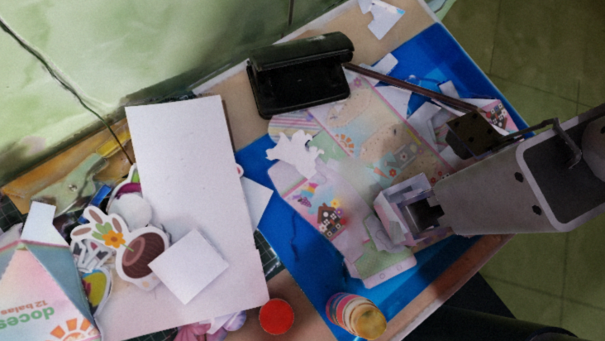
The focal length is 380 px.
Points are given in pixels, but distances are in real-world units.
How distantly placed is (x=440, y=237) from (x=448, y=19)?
5.430 feet

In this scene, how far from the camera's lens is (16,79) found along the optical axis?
0.292 m

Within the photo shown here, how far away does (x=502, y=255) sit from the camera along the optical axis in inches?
58.90

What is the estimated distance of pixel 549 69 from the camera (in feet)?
5.741

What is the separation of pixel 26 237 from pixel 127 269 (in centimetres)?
8.1

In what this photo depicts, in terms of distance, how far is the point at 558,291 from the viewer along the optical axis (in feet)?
4.859

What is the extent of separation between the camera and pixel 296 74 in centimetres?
43.6

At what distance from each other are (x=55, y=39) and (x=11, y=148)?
133mm

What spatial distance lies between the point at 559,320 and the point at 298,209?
5.167 ft

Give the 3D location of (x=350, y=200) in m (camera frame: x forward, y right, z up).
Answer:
(0.409, 0.053, -0.033)

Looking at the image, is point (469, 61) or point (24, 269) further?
point (469, 61)

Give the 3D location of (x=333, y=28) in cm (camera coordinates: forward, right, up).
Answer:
(47.0, 3.9, 17.6)

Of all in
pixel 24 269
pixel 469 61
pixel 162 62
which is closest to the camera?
pixel 24 269

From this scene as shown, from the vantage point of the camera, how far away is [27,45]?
0.897ft

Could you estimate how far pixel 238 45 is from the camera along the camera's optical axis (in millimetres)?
440

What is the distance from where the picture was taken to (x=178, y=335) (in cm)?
35.2

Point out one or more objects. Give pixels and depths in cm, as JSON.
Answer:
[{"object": "pastel paper gift box", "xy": [35, 274], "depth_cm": 31.3}, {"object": "small white paper square", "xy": [192, 254], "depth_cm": 35.9}, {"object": "printed paper sheet", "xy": [332, 207], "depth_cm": 40.5}, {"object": "blue mat", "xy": [316, 266], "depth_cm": 39.2}, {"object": "long white paper sheet", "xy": [188, 161], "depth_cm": 38.4}]

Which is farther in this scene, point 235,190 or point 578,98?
point 578,98
